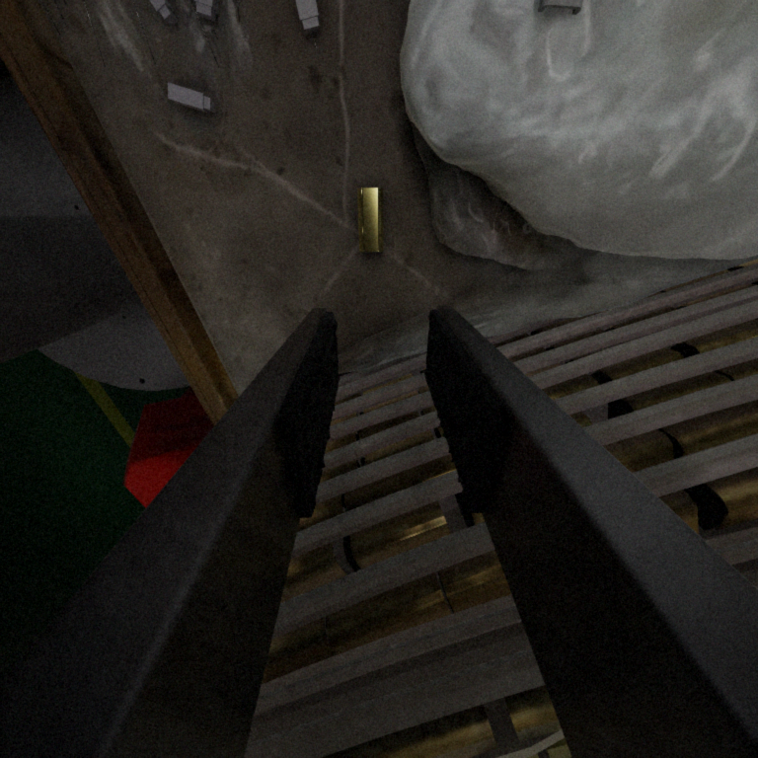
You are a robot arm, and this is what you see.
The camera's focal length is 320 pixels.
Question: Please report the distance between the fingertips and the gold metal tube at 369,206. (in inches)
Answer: 5.8 inches.

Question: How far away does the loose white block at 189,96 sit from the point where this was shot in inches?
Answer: 7.0 inches.

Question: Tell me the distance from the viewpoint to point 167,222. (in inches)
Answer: 8.5 inches.

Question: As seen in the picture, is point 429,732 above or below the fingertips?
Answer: Below.

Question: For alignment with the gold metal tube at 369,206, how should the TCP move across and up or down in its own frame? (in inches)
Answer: Left: 0.2 inches, then up: 1.6 inches.

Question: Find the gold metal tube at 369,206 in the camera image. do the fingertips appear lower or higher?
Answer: Lower.

